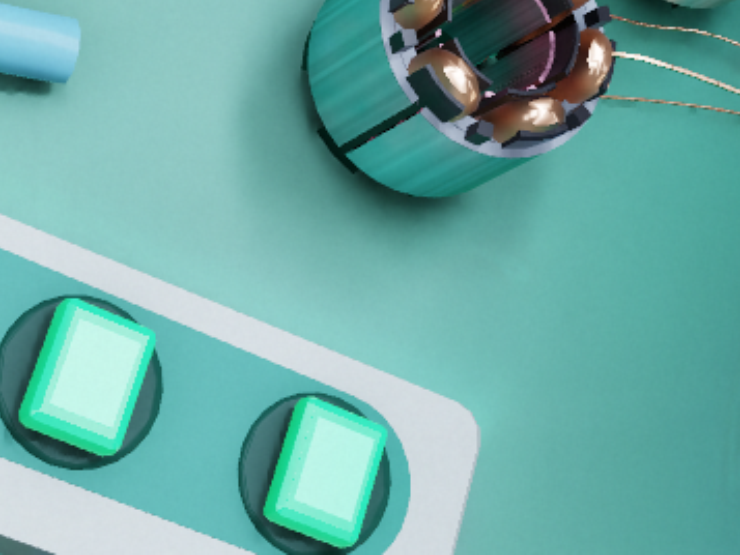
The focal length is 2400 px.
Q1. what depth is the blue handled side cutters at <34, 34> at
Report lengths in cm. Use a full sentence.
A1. The blue handled side cutters at <34, 34> appears at a camera distance of 33 cm.

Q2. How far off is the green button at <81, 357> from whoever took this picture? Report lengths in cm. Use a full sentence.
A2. The green button at <81, 357> has a depth from the camera of 31 cm.

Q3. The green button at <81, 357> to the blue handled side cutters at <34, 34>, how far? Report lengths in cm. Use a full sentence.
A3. The green button at <81, 357> and the blue handled side cutters at <34, 34> are 5 cm apart.

